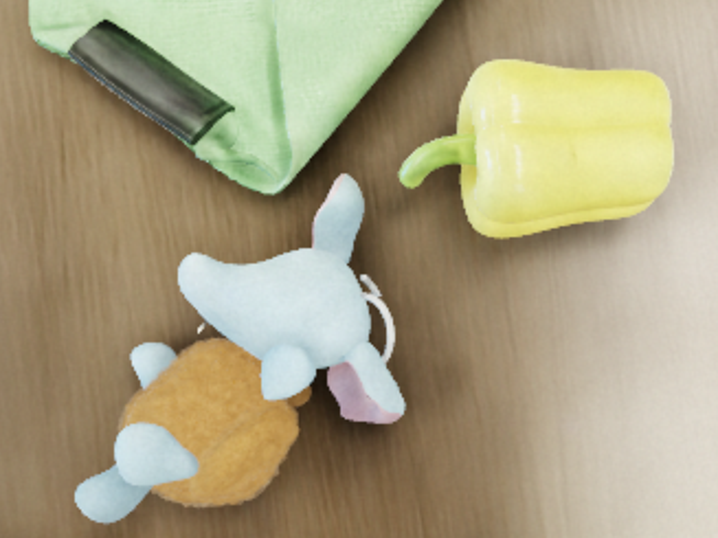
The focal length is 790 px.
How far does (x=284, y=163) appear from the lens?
24.4 cm

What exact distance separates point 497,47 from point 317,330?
0.11 meters

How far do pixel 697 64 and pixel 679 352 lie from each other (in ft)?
0.30

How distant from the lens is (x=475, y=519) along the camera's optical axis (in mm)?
229

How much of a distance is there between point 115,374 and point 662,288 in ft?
0.55

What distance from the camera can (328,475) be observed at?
23.5cm

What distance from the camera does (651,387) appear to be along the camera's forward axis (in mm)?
229

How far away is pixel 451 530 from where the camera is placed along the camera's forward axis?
9.02 inches

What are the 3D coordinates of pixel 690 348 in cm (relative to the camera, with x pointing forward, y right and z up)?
(22.9, 10.1, -2.4)

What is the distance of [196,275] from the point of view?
201 mm

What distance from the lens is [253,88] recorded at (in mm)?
252

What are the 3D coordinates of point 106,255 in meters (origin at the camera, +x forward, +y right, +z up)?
(0.252, -0.076, 0.003)

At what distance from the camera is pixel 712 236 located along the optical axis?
23.4 cm

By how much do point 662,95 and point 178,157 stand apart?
0.473ft
